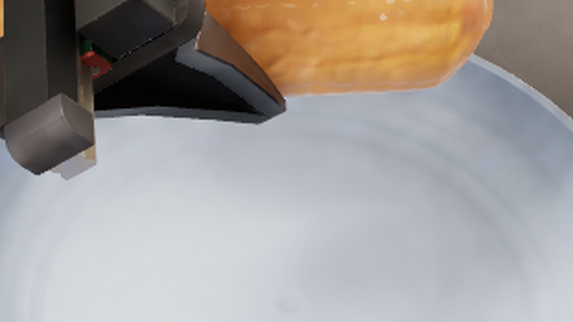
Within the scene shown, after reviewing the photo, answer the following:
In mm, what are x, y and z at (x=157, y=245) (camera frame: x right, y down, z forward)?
(-38, 25, 463)

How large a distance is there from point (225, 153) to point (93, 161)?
17.9 cm

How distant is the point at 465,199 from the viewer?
1.574 feet

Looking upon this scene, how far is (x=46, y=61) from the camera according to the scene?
310mm

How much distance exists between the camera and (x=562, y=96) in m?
0.528

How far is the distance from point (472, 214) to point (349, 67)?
0.096 meters

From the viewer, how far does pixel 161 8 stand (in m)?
0.319

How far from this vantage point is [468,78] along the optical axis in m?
0.490

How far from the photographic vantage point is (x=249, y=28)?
0.388 metres

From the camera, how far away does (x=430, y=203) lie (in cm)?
47.8

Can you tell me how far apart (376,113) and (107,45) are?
0.615ft

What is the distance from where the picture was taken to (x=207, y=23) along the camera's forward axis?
363 millimetres

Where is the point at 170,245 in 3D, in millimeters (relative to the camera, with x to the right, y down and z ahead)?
(-35, 25, 463)

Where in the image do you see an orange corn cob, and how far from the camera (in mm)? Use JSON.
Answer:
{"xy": [378, 24], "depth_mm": 393}
